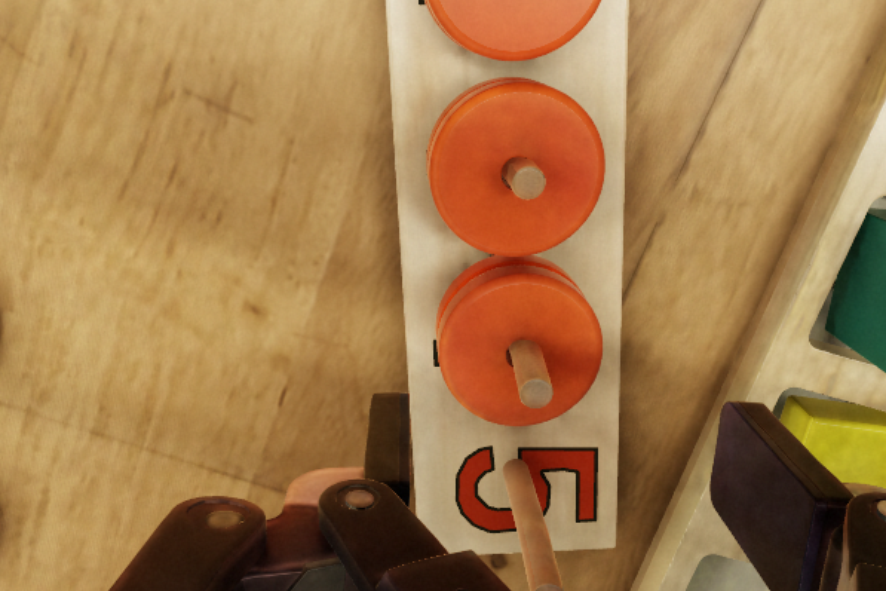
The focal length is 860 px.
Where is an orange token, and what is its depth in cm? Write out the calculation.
Pixel: (474, 314)
Opposite edges: (461, 403), (577, 288)
Size in the image = sqrt((577 - 461)^2 + (403 - 288)^2) = 163 px
Real size: about 3.7 cm
Depth = focal length * real size / size in the image = 860 * 3.7 / 163 = 19.5 cm
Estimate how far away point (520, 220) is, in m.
0.182
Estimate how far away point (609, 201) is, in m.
0.201
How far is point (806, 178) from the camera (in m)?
0.212
